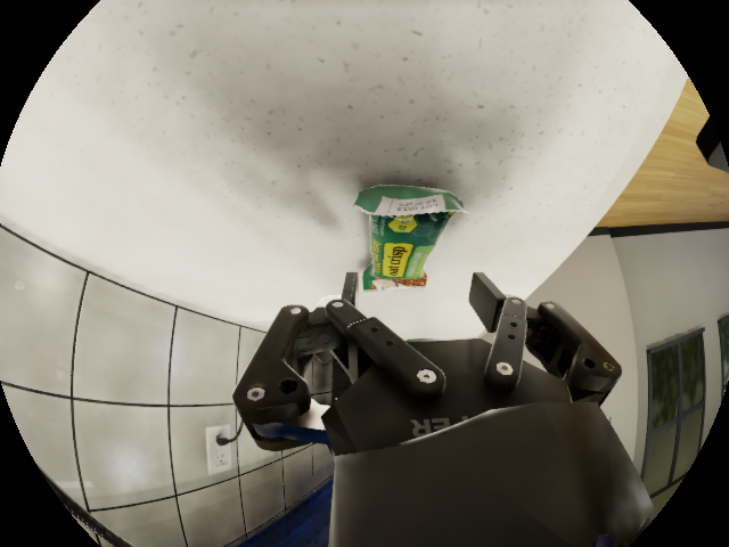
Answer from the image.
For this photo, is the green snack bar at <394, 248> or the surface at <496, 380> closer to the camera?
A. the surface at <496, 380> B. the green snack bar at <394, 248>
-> A
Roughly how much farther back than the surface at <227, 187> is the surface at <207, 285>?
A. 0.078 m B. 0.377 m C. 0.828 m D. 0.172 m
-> D
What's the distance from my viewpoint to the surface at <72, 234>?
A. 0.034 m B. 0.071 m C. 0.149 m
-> C
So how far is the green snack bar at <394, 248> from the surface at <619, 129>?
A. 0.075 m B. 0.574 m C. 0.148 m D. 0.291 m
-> C
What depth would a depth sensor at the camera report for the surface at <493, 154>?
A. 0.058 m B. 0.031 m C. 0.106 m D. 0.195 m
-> C
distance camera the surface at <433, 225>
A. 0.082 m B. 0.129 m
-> B
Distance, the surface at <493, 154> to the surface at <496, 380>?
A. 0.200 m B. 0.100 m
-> B
